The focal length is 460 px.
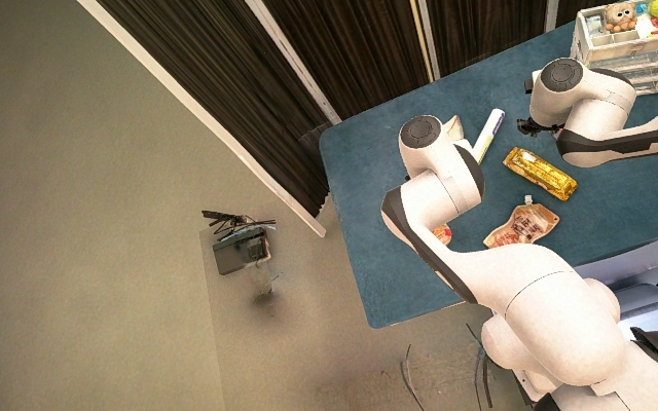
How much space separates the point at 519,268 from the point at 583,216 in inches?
31.24

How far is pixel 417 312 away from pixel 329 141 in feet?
2.156

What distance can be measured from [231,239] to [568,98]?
1.829 m

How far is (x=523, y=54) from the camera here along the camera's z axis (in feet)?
4.801

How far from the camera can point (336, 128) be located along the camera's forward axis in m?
1.601

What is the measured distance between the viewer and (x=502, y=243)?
4.142 ft

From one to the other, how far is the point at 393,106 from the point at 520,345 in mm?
955

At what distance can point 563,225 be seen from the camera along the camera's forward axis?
1248mm

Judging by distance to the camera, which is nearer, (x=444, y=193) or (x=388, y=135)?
(x=444, y=193)

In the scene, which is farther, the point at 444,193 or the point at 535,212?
the point at 535,212

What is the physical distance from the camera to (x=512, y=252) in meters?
0.609

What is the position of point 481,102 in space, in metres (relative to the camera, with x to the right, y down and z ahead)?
(0.486, -0.329, 1.455)

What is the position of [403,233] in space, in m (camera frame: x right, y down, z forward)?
(0.123, 0.047, 0.753)

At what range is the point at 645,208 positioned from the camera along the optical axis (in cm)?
119.7

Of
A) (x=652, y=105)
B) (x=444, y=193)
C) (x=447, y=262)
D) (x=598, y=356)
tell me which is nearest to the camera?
(x=598, y=356)

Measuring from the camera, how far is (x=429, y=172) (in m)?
0.779

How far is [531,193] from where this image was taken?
4.285 feet
